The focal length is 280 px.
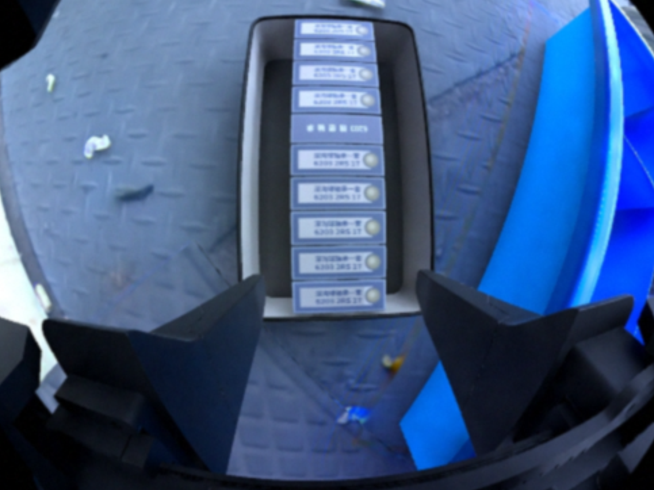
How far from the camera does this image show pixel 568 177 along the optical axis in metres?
0.126

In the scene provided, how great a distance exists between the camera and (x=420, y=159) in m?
0.144

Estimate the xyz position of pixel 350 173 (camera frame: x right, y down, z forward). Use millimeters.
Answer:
(11, -34, 131)

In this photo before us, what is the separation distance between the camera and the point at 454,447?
11.8 cm

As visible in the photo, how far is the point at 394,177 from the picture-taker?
17.8 centimetres

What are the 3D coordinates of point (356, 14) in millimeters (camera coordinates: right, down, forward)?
(24, -187, 175)

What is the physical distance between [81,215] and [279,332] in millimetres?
185

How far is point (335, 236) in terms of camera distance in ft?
0.430

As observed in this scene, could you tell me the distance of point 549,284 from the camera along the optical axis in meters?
0.116

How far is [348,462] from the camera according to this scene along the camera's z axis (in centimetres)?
17.2

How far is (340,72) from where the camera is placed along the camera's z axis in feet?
0.421

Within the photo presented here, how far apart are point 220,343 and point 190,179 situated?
0.472 ft

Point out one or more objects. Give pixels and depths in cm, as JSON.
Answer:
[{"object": "small box", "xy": [336, 255], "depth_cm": 13.1}]

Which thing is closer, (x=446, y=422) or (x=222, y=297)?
(x=222, y=297)

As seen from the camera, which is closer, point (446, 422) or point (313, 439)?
point (446, 422)

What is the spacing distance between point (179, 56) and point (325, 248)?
0.194 m

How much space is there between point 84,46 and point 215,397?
13.28 inches

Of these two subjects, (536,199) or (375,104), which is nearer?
(375,104)
